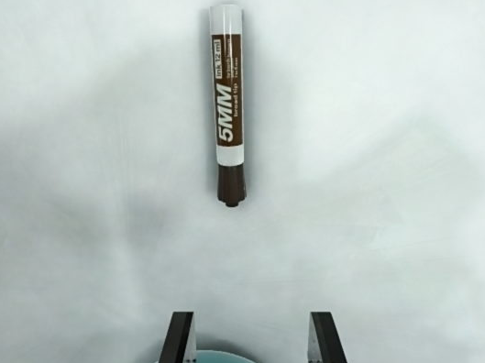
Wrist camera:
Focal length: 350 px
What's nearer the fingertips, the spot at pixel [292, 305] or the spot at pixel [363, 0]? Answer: spot at pixel [292, 305]
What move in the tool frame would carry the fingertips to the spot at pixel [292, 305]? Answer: right by 3.3 cm / down by 7.7 cm / forward by 11.1 cm
